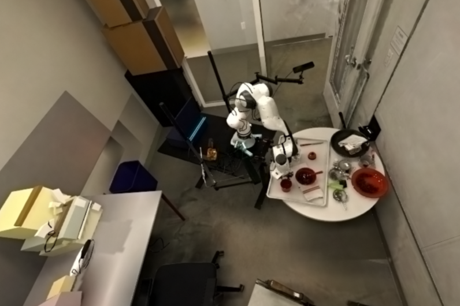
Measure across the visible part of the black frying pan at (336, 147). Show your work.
Real size ≈ 27.1 cm
Opposite edges: (334, 151), (355, 129)
Apparent size = √((355 − 334)² + (151 − 129)²) = 30 px
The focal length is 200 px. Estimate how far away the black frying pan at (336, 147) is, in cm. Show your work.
Depth = focal length × real size / apparent size = 200 × 27.1 / 30 = 180.7 cm
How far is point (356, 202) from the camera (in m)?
1.465
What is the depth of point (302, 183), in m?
1.586
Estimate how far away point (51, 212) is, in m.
1.401
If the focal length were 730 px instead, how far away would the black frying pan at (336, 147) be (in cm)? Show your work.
Depth = focal length × real size / apparent size = 730 × 27.1 / 30 = 659.4 cm
